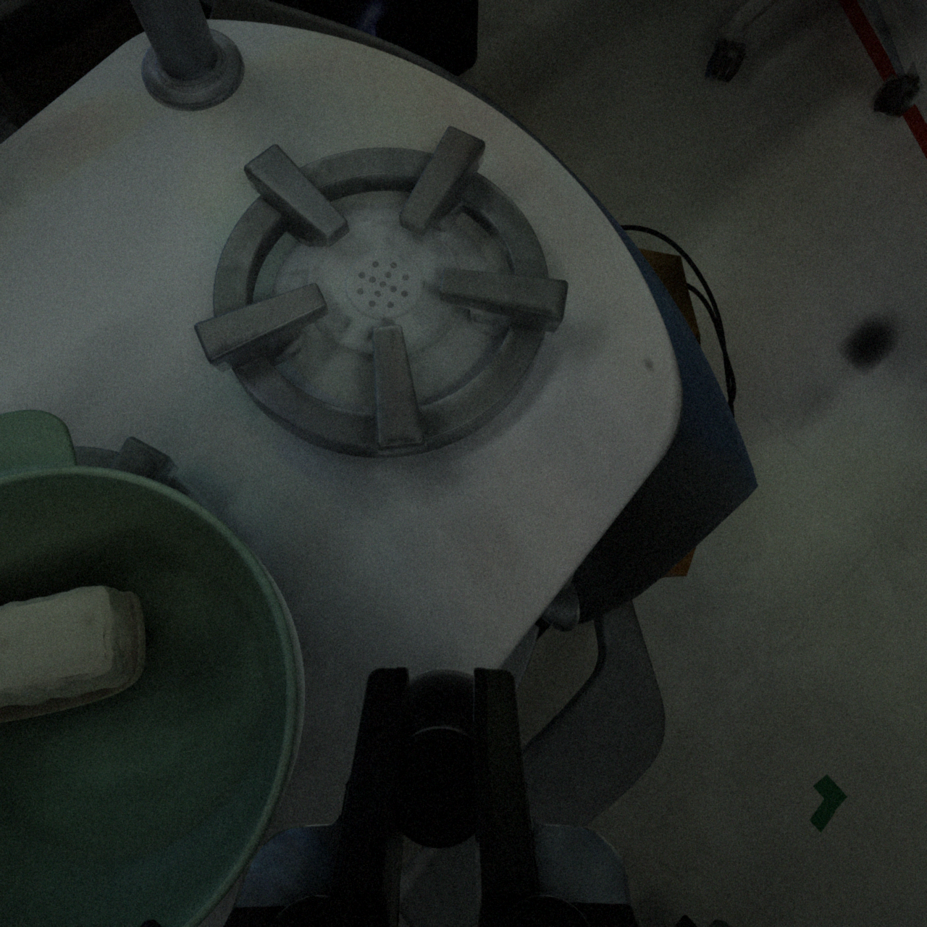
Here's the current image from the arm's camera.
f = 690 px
Query: How far forward is the white toy food at (72, 641), measured from the fingertips along where the gripper points? No need to be exact. Reply in plain English.
Result: Moving straight along its axis, the tool tip reaches the level of the white toy food at (72, 641) after 0.04 m.
Query: The gripper needs to line up with the white toy food at (72, 641); what side-to-side move does that take? No need to be exact. Reply in plain English.
Result: The TCP must translate sideways to align with the white toy food at (72, 641), by 0.10 m to the left.
